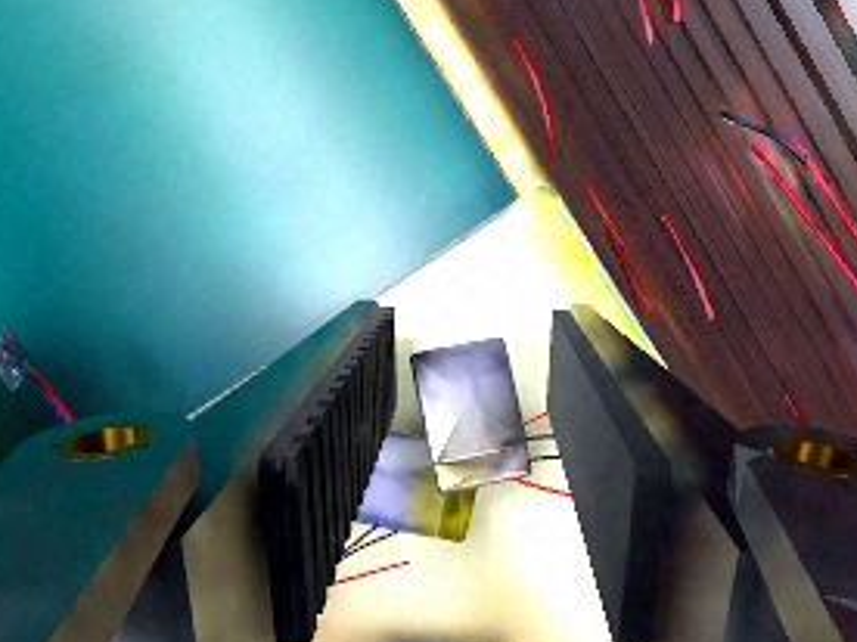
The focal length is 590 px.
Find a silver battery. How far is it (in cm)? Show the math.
Position in the image: (464, 401)
Edges: (472, 341), (500, 480)
Span in the image = sqrt((500 - 472)**2 + (480 - 341)**2) = 142 px
Real span ~ 2.8 cm
Depth = focal length * real span / span in the image = 590 * 2.8 / 142 = 11.6 cm
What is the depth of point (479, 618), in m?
0.130
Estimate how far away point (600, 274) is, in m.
0.128
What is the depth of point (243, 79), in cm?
16.2
